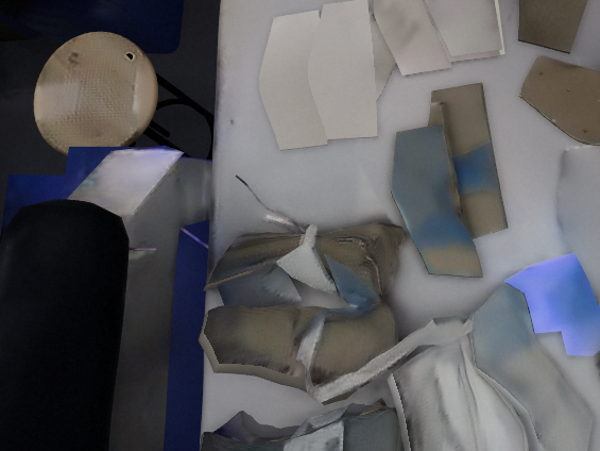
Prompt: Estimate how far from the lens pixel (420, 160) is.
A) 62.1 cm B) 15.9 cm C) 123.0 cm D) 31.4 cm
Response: A)

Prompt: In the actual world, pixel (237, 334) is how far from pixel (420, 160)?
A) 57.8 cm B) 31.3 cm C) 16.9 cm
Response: B)

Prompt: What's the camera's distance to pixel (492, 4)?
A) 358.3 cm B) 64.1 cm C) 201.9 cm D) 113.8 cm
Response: B)

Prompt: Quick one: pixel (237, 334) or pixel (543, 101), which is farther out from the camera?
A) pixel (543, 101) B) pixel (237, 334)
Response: A)

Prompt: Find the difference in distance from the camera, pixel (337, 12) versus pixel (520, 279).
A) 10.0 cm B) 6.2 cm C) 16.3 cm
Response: A)

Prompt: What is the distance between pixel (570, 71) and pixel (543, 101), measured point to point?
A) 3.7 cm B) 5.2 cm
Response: B)

